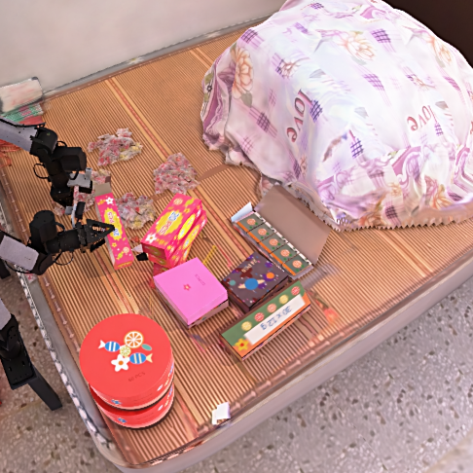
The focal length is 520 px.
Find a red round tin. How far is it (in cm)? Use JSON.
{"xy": [139, 379], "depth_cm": 99.7}
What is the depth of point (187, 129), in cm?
189.5
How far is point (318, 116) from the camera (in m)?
1.429
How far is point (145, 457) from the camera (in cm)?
110.9
